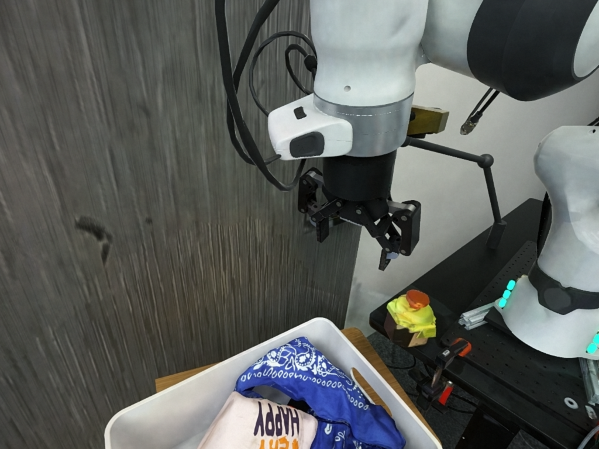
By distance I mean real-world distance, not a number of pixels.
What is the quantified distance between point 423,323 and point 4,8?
0.773m

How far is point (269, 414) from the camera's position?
49.0 cm

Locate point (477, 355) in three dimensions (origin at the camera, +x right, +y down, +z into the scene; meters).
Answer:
(0.340, 0.251, 0.640)

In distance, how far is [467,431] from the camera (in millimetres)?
750

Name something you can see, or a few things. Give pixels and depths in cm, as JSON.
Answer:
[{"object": "clamp", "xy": [434, 389], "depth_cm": 63.5}]

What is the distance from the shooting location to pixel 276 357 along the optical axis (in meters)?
0.586

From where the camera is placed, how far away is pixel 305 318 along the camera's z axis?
0.979 metres

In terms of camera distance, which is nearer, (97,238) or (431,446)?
(431,446)

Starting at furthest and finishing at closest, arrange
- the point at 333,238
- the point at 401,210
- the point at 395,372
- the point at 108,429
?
the point at 395,372
the point at 333,238
the point at 108,429
the point at 401,210

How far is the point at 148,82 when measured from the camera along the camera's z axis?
50.3 centimetres

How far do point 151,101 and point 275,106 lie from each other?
0.725ft

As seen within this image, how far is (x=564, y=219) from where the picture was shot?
556 mm

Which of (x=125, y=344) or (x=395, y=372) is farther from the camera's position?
(x=395, y=372)

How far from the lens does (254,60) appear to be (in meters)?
0.389

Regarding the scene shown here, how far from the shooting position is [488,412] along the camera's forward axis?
2.279ft

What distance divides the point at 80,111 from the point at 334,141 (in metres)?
0.398

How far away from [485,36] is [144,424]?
0.623 m

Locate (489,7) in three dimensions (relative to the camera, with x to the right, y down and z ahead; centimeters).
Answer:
(12.2, -13.9, 21.5)
